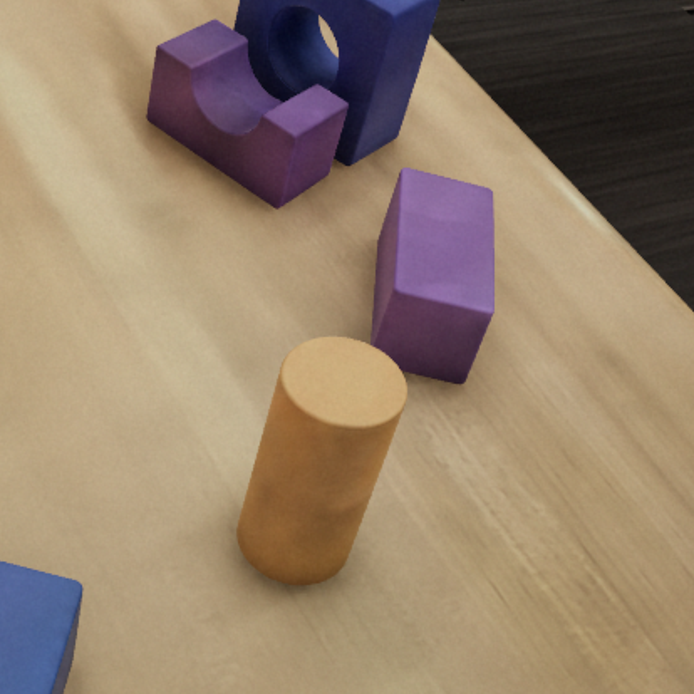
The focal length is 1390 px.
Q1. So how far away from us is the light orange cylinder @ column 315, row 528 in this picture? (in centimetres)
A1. About 42.5cm.

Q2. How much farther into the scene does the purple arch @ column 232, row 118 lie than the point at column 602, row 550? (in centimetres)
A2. Approximately 10.0cm.

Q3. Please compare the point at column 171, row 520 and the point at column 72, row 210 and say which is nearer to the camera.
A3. I'd say the point at column 171, row 520.

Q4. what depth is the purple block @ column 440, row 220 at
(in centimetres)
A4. Its depth is about 54.0cm.

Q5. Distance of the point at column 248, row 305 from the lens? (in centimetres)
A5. I'd say 53.8cm.

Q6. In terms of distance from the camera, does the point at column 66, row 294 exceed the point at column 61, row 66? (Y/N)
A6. N

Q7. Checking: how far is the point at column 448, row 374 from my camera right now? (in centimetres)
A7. Depth: 52.9cm.

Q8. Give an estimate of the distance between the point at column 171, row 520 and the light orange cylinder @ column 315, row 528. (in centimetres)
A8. 5.5cm or so.

